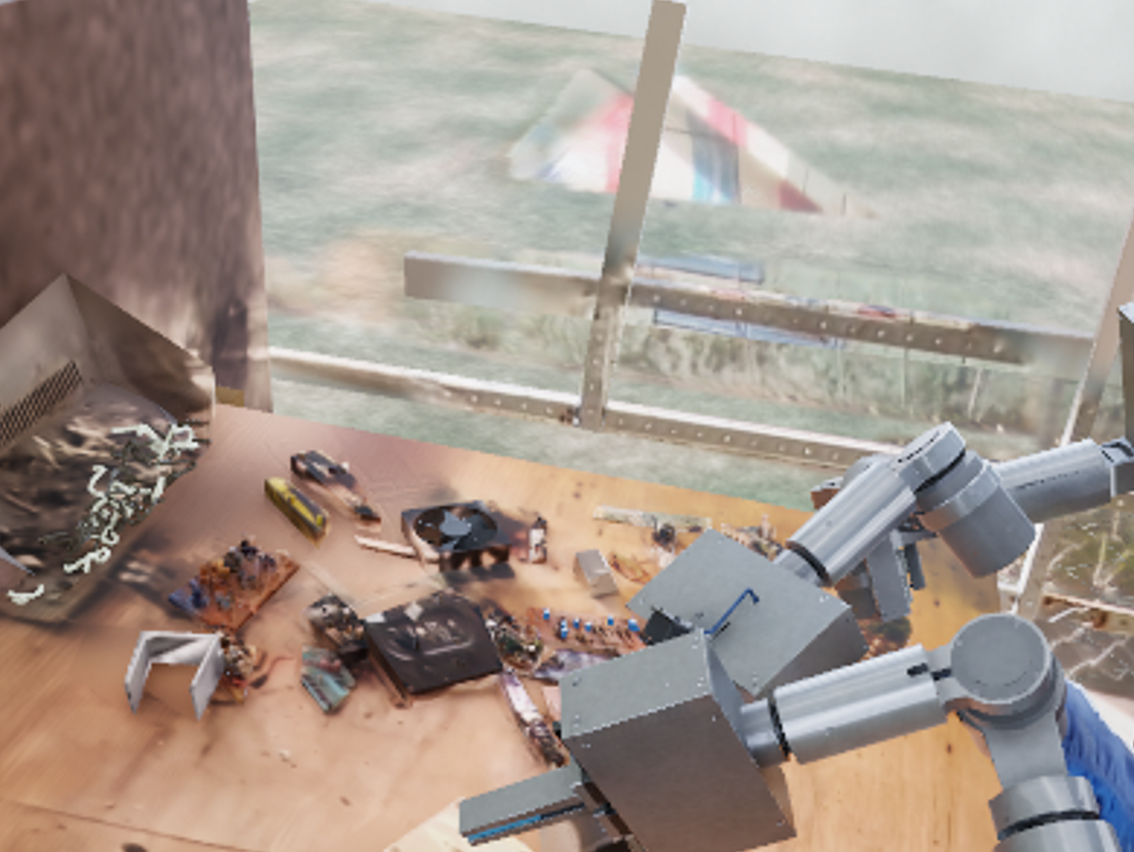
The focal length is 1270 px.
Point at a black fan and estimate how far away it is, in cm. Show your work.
Location: (475, 536)
Endpoints: (407, 543), (502, 529)
Span in the image = sqrt((502 - 407)^2 + (543 - 529)^2) = 96 px
Actual span: about 11.9 cm
Depth = focal length * actual span / span in the image = 1270 * 11.9 / 96 = 157.4 cm
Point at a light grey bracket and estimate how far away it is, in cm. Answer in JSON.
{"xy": [155, 652], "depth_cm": 132.3}
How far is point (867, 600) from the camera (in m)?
1.099
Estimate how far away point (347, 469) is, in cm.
165.4
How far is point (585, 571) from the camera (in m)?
1.491
